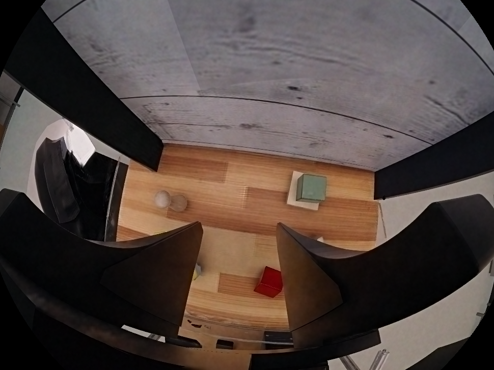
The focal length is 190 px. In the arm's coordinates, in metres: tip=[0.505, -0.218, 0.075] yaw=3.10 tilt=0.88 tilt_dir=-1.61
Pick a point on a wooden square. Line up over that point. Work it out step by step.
Wooden square: at (293, 202)
Where the gripper would land: (245, 222)
Error right in the picture ≈ 0.061 m
Error up in the picture ≈ 0.025 m
Picture right, in the arm's axes = (cos(yaw), sin(yaw)) = (cos(3.10), sin(3.10)) = (-0.999, 0.042)
Picture up, in the arm's axes = (-sin(yaw), cos(yaw)) = (-0.042, -0.999)
Move = error right · picture right + error up · picture up = 0.061 · (-0.999, 0.042) + 0.025 · (-0.042, -0.999) = (-0.062, -0.022) m
New position = tip + move = (0.505, -0.218) + (-0.062, -0.022) = (0.443, -0.240) m
Length of the move = √((-0.062)² + (-0.022)²) = 0.066 m
Lined up to begin with (within 0.02 m)? 0.066 ≥ 0.02, so no
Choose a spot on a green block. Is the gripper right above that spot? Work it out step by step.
Green block: at (311, 191)
Where the gripper would land: (245, 222)
Error right in the picture ≈ 0.076 m
Error up in the picture ≈ 0.034 m
Picture right, in the arm's axes = (cos(yaw), sin(yaw)) = (cos(3.10), sin(3.10)) = (-0.999, 0.042)
Picture up, in the arm's axes = (-sin(yaw), cos(yaw)) = (-0.042, -0.999)
Move = error right · picture right + error up · picture up = 0.076 · (-0.999, 0.042) + 0.034 · (-0.042, -0.999) = (-0.077, -0.031) m
New position = tip + move = (0.505, -0.218) + (-0.077, -0.031) = (0.428, -0.249) m
Length of the move = √((-0.077)² + (-0.031)²) = 0.083 m
Lined up (within 0.02 m)? 0.083 ≥ 0.02, so no
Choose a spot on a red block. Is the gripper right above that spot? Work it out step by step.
Red block: at (272, 278)
Where the gripper would land: (245, 222)
Error right in the picture ≈ 0.034 m
Error up in the picture ≈ -0.073 m
Picture right, in the arm's axes = (cos(yaw), sin(yaw)) = (cos(3.10), sin(3.10)) = (-0.999, 0.042)
Picture up, in the arm's axes = (-sin(yaw), cos(yaw)) = (-0.042, -0.999)
Move = error right · picture right + error up · picture up = 0.034 · (-0.999, 0.042) + (-0.073) · (-0.042, -0.999) = (-0.031, 0.074) m
New position = tip + move = (0.505, -0.218) + (-0.031, 0.074) = (0.474, -0.144) m
Length of the move = √((-0.031)² + 0.074²) = 0.080 m
Lined up (within 0.02 m)? 0.080 ≥ 0.02, so no
